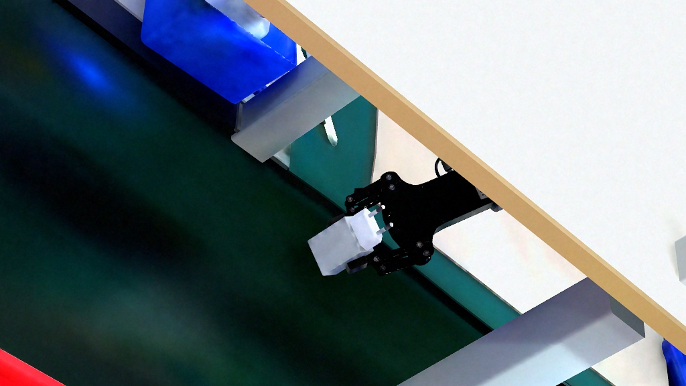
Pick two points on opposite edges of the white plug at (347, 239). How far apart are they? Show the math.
Physical size ≈ 6.9 cm
Edges: (316, 260), (376, 222)
Size in pixels = √((376 - 316)² + (260 - 222)²) = 71 px
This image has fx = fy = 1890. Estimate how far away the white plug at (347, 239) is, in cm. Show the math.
Distance = focal length × physical size / size in pixels = 1890 × 6.9 / 71 = 183.7 cm
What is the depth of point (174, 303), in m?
1.60
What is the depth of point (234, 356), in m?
1.63
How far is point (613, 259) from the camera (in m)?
1.18
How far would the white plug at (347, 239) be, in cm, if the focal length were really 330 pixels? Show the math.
Distance = focal length × physical size / size in pixels = 330 × 6.9 / 71 = 32.1 cm
